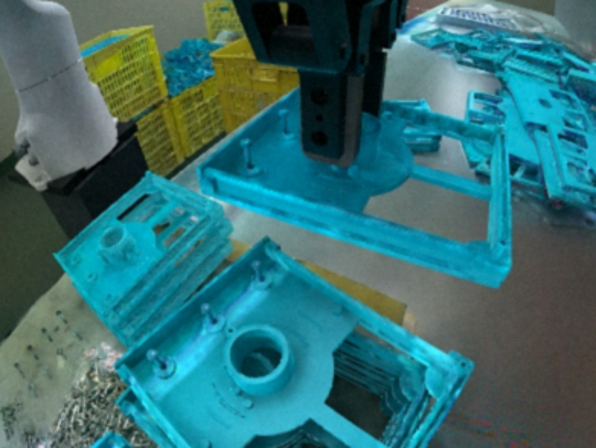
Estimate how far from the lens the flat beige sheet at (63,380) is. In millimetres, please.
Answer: Approx. 202 mm.
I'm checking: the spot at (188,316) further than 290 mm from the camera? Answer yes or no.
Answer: No.
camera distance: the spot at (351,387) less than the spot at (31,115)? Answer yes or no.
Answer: Yes.
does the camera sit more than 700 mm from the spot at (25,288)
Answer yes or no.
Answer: Yes.
